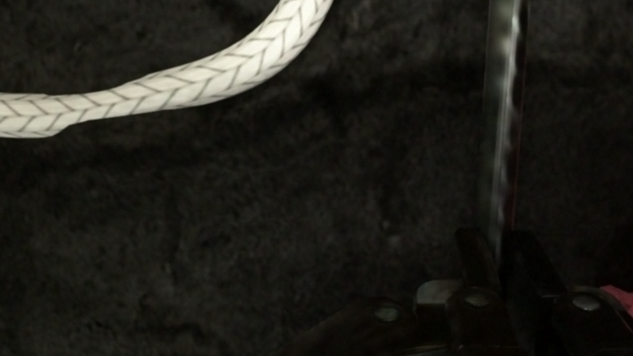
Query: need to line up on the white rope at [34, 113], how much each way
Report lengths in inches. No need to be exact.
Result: The move is 5 inches to the left and 1 inch up.
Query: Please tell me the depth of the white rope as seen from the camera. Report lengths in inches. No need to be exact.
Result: That's 7 inches.
